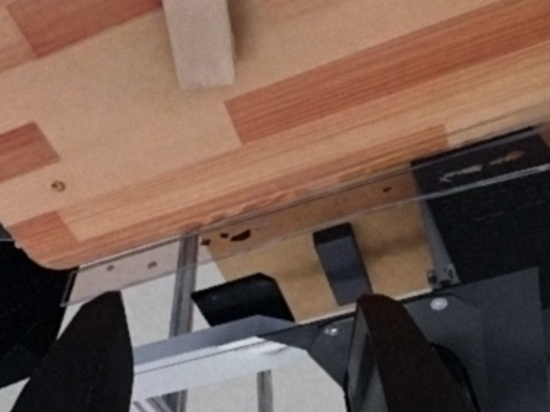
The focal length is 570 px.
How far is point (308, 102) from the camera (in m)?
0.328
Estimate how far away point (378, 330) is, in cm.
12.0
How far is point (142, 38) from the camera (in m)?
0.303
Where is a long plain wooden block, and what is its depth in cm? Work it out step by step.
Position in the image: (199, 51)
Edge pixels: (165, 19), (227, 11)
Apparent size = √((227 − 165)² + (19 − 11)²) = 63 px
Real size ≈ 3.0 cm
Depth = focal length × real size / apparent size = 570 × 3.0 / 63 = 27.1 cm
